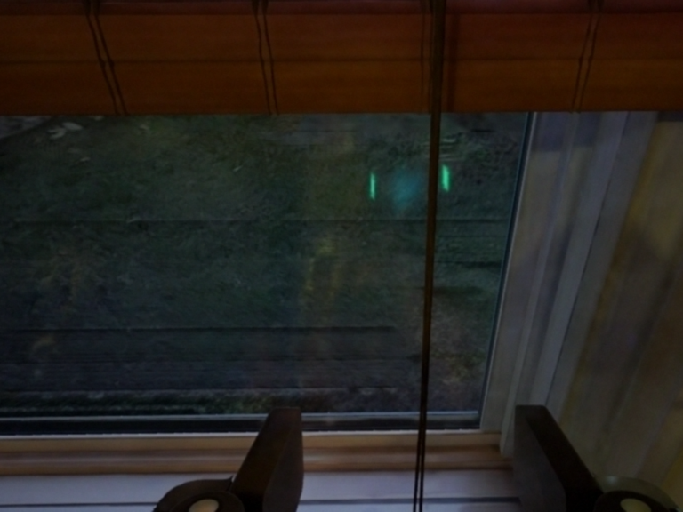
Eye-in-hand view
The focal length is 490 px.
point (278, 9) distance (gripper tips): 13 centimetres
planar gripper move to point (597, 213): 9 centimetres right and 5 centimetres up
sideways alignment to point (617, 458): 12 centimetres right
approach-axis distance from the jaw tips to point (617, 458): 14 centimetres
